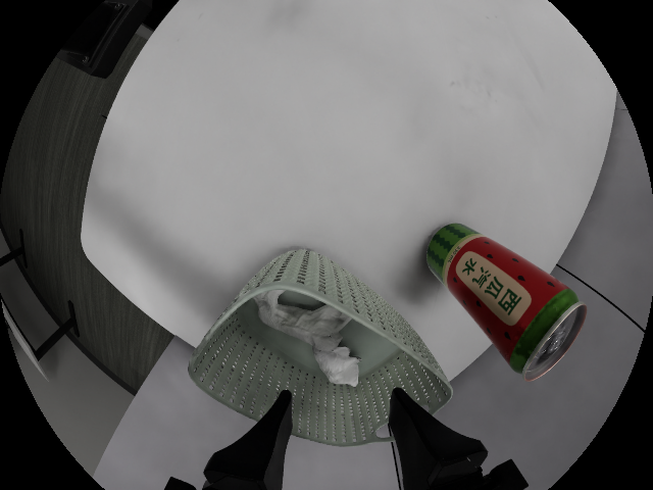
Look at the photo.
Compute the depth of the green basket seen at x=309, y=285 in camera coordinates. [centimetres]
11.4 cm
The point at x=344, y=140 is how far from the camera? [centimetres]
17.0 cm
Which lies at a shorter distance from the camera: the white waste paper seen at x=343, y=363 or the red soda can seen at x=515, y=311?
The red soda can
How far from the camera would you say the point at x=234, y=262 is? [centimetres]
20.5 cm
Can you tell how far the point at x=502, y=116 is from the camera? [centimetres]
15.6 cm
